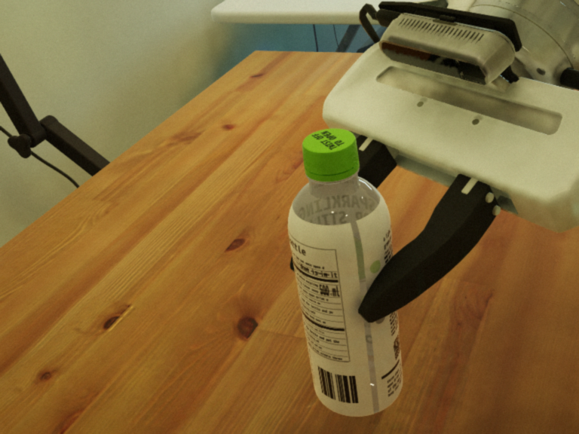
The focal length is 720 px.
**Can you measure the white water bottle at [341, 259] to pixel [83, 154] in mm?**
Approx. 745 millimeters.

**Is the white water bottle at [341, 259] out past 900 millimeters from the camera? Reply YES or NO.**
NO.

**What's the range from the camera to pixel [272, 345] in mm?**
Approx. 628 millimeters.

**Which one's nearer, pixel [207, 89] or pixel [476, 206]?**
Pixel [476, 206].

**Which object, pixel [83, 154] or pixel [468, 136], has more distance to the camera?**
Pixel [83, 154].

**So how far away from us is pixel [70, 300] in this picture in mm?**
Approx. 729 millimeters.

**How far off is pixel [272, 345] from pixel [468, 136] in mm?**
Approx. 282 millimeters.

